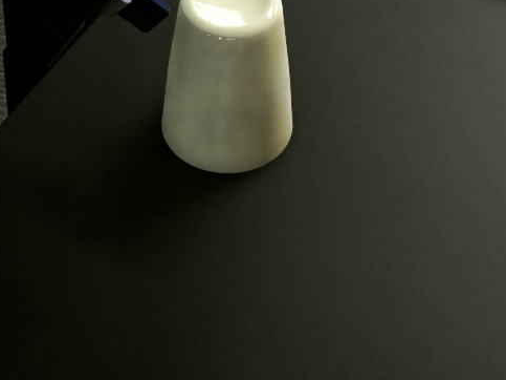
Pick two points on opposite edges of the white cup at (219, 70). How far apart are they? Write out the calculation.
True span ≈ 7.2 cm
Edge pixels: (167, 70), (289, 70)
Span in the image = 289 − 167 = 122 px
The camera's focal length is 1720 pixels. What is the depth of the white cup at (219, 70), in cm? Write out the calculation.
Distance = focal length × true span ÷ span in the image = 1720 × 7.2 ÷ 122 = 101.5 cm
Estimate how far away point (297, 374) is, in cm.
94.1
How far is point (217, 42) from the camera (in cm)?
98.4
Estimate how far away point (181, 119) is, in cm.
103.3
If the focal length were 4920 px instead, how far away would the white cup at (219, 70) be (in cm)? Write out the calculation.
Distance = focal length × true span ÷ span in the image = 4920 × 7.2 ÷ 122 = 290.4 cm
